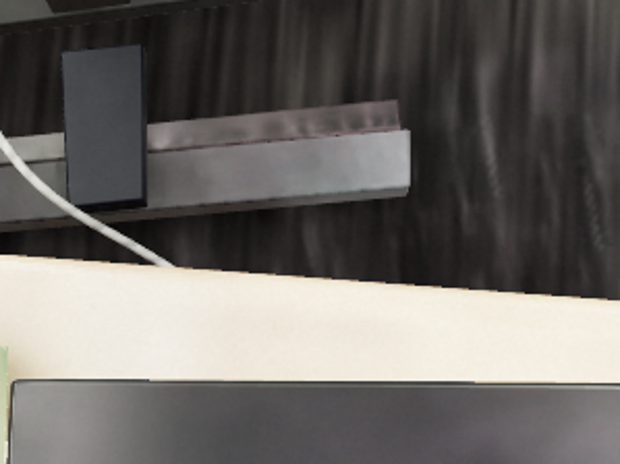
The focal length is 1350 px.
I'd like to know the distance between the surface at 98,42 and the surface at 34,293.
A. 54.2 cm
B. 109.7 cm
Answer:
B.
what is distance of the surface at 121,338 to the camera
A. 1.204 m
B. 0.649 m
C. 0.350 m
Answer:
C.
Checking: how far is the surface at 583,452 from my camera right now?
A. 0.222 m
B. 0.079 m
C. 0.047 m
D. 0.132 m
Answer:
D.
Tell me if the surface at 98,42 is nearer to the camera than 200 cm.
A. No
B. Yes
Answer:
B.
